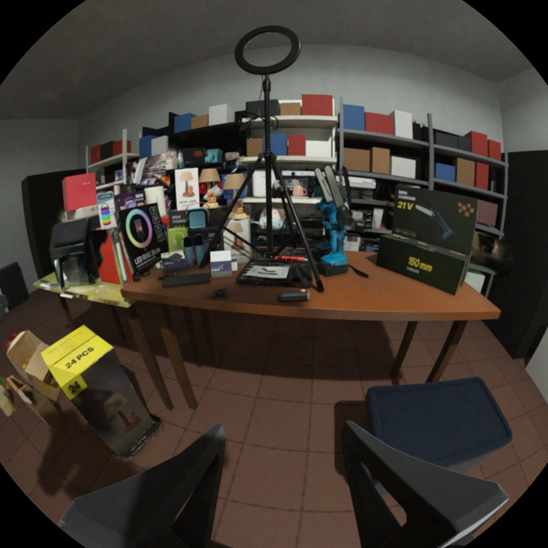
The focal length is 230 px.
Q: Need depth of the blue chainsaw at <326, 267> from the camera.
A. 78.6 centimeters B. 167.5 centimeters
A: A. 78.6 centimeters
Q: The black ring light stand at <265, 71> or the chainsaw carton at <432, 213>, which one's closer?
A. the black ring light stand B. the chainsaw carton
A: A. the black ring light stand
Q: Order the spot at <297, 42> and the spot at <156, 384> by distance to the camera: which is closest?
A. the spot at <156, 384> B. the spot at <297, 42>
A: B. the spot at <297, 42>
